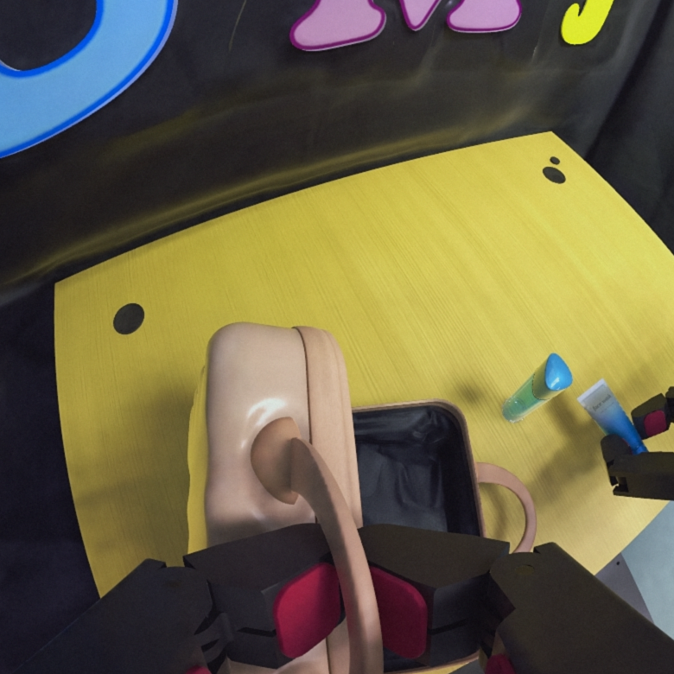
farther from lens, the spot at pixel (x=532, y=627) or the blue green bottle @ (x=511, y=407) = The blue green bottle @ (x=511, y=407).
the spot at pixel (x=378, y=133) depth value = 552 millimetres.
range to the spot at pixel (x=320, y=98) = 442 millimetres.
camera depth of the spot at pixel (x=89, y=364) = 536 millimetres.
